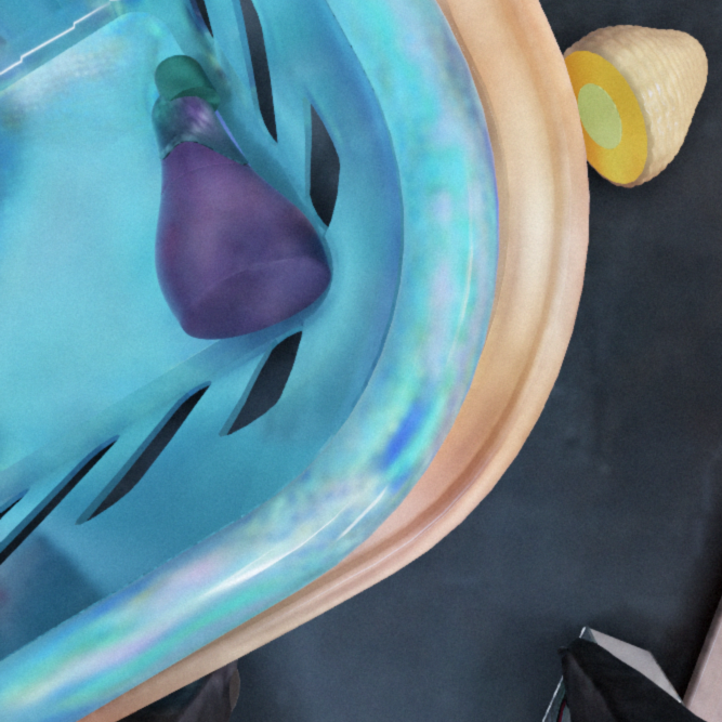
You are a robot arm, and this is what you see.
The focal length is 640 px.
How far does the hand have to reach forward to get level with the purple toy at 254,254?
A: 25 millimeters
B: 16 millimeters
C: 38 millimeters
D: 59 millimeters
D: 59 millimeters
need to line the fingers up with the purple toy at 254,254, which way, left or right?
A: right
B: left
B: left
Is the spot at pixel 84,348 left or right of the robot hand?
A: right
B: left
B: left
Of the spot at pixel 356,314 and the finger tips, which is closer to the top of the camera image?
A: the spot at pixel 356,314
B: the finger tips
A: the spot at pixel 356,314
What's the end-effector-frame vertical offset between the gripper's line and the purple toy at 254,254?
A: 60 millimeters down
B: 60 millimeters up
B: 60 millimeters up
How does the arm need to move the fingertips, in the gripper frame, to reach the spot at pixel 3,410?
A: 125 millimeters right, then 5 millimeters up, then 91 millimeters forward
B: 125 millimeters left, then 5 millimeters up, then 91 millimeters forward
B: 125 millimeters left, then 5 millimeters up, then 91 millimeters forward
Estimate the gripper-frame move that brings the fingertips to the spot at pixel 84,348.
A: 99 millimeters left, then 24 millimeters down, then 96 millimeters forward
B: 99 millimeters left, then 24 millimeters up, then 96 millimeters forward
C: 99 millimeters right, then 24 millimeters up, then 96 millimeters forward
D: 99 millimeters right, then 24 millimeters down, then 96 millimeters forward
B: 99 millimeters left, then 24 millimeters up, then 96 millimeters forward
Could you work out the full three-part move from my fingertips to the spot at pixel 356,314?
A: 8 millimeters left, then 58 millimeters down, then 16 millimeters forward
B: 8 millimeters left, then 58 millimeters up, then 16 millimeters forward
B: 8 millimeters left, then 58 millimeters up, then 16 millimeters forward
